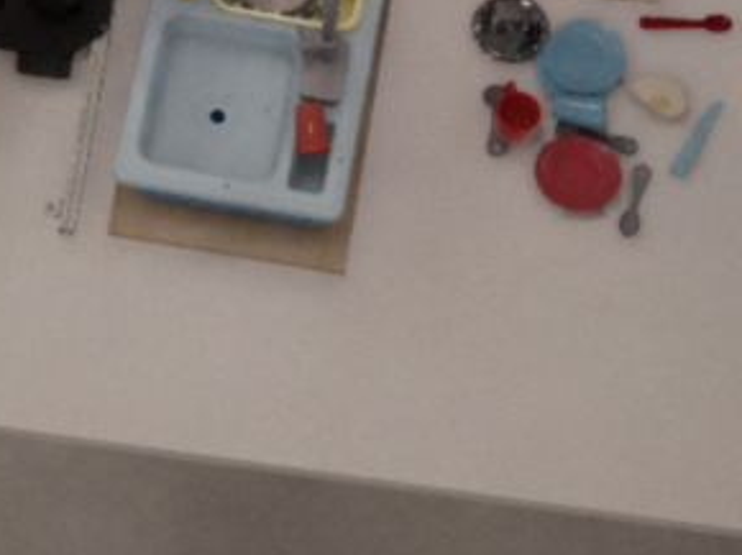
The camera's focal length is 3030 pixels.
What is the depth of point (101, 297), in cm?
361.3
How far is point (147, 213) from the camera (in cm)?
365.1
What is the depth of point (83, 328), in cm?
359.4
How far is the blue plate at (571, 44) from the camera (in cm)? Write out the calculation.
True span ≈ 9.8 cm
Opposite edges: (550, 73), (620, 38)
Apparent span = √((620 - 550)² + (73 - 38)²) = 78 px
Distance = focal length · true span / apparent span = 3030 · 9.8 / 78 = 380.7 cm
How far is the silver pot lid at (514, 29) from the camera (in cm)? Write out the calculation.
True span ≈ 9.8 cm
Opposite edges: (470, 29), (550, 29)
Apparent span = 550 - 470 = 80 px
Distance = focal length · true span / apparent span = 3030 · 9.8 / 80 = 371.2 cm
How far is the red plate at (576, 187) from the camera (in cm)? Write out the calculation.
True span ≈ 9.7 cm
Opposite edges: (540, 173), (621, 173)
Apparent span = 621 - 540 = 81 px
Distance = focal length · true span / apparent span = 3030 · 9.7 / 81 = 362.9 cm
